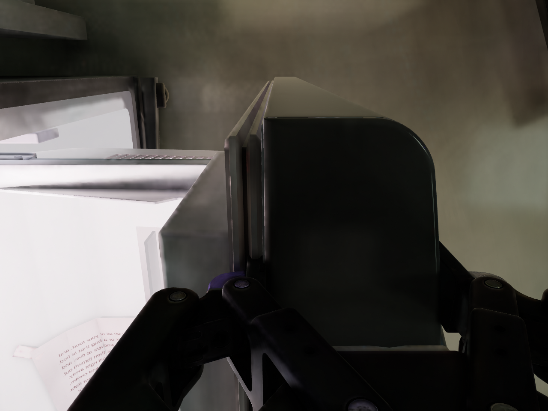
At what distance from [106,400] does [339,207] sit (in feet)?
0.269

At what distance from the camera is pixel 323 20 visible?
0.772 metres

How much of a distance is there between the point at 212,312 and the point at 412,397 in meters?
0.058

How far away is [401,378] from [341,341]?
58 mm

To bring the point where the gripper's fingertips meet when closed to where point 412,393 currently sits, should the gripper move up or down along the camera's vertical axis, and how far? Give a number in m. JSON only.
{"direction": "down", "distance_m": 0.019}

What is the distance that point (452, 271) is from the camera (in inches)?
5.21

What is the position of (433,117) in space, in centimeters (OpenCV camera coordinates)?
(33.4, -18.5, 83.0)

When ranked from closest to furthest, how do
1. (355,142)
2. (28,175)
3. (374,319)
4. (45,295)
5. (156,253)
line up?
1. (355,142)
2. (374,319)
3. (156,253)
4. (28,175)
5. (45,295)

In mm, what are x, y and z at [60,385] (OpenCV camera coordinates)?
(-391, 328, 725)

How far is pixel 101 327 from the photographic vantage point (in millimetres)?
759

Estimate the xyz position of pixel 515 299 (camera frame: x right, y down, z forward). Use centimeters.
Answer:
(6.9, 2.7, 11.3)

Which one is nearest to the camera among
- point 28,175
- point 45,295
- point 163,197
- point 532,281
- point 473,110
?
point 163,197

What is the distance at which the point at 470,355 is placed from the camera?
0.283 ft

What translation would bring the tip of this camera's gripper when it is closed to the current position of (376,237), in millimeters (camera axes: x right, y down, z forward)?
(6, -10, -42)

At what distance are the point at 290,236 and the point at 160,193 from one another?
0.309 m

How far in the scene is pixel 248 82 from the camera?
31.98 inches

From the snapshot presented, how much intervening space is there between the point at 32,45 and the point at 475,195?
3.224 feet

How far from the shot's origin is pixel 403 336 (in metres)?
0.143

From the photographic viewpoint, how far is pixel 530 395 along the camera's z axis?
7.5 centimetres

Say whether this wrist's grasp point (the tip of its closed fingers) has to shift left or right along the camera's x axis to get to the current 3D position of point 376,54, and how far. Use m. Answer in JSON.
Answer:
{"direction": "right", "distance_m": 0.177}

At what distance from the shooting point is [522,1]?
757mm

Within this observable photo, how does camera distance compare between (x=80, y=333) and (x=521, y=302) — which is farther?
(x=80, y=333)

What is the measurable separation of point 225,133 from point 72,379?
563 mm

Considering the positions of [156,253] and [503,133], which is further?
[503,133]

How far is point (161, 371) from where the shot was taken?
9.4 cm

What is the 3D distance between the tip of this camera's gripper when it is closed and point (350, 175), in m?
0.057

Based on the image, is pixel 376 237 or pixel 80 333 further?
pixel 80 333
